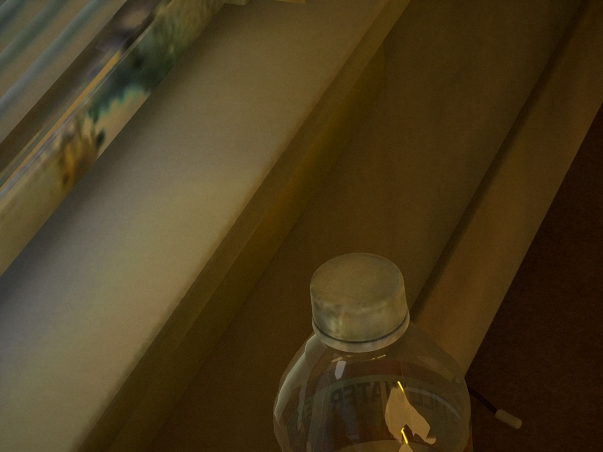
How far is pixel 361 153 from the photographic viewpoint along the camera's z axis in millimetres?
1308

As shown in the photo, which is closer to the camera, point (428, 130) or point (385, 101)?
point (385, 101)

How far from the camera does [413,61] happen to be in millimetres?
1382

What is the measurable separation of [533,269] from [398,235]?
35.6 cm

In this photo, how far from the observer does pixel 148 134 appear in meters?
1.045

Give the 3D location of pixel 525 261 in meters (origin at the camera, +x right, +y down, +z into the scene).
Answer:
(0.220, 0.034, 1.748)

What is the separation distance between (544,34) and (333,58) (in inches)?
26.48

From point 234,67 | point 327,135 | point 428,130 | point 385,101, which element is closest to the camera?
point 234,67

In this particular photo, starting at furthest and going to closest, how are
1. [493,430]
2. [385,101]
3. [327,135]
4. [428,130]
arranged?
[493,430] → [428,130] → [385,101] → [327,135]

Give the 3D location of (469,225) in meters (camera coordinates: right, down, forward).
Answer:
(0.147, 0.000, 1.558)

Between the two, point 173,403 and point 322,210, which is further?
point 322,210

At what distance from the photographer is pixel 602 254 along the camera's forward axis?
1.744 m

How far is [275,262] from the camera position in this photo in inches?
46.83

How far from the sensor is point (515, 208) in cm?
168.3

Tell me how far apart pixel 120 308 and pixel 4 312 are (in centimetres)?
6.2

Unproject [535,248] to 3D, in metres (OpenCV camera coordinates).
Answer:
(0.232, 0.022, 1.762)

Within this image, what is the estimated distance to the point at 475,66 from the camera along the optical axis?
5.025 feet

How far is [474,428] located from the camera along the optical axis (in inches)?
61.91

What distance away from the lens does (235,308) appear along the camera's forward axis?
3.608 feet

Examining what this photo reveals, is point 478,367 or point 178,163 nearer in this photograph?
point 178,163

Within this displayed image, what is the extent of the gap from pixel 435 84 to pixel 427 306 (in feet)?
0.610

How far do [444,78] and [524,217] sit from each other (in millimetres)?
299

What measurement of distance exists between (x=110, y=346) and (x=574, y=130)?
1.031 m
